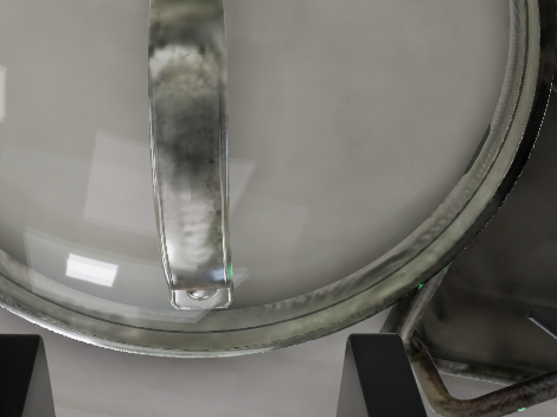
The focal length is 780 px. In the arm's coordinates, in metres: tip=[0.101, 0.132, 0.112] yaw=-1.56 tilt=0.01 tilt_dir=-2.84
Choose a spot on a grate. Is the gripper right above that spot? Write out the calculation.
Grate: at (488, 404)
Spot straight below the gripper: (196, 192)
Offset right in the image ≈ 0.079 m
Offset up in the image ≈ -0.084 m
Image right, in the arm's axes = (cos(yaw), sin(yaw)) = (cos(-1.56), sin(-1.56)) = (0.011, -1.000)
Image up, in the arm's axes = (-sin(yaw), cos(yaw)) = (1.000, 0.011)
Move = offset right * image right + offset up * image up = 0.079 * (0.011, -1.000) + (-0.084) * (1.000, 0.011) = (-0.083, -0.080) m
Goal = tip + move = (0.101, 0.132) + (-0.083, -0.080) = (0.018, 0.052) m
Length of the move = sqrt((-0.083)^2 + (-0.080)^2) = 0.115 m
Lined up (within 0.02 m)? 0.115 >= 0.02, so no
